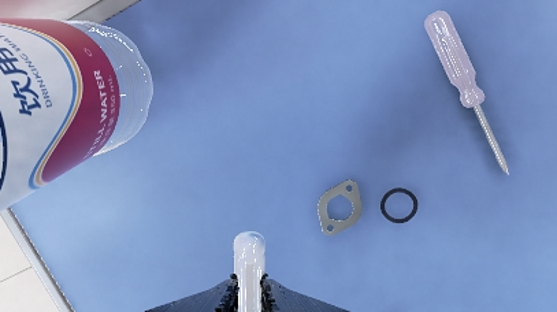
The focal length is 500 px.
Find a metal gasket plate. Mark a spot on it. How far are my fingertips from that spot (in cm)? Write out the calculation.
Where the fingertips would meet: pixel (250, 292), depth ≈ 20.0 cm
Metal gasket plate: pixel (355, 197), depth ≈ 24.1 cm
Ahead = object depth - fingertip depth = 24.1 - 20.0 = 4.1 cm
Right of the fingertips ≈ 5.1 cm
Down from the fingertips ≈ -3.2 cm
Distance = √(ahead² + right² + down²) = √(4.1² + 5.1² + (-3.2)²) = 7.3 cm
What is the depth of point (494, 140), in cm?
22.4
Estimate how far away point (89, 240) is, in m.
0.265
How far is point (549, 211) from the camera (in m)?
0.234
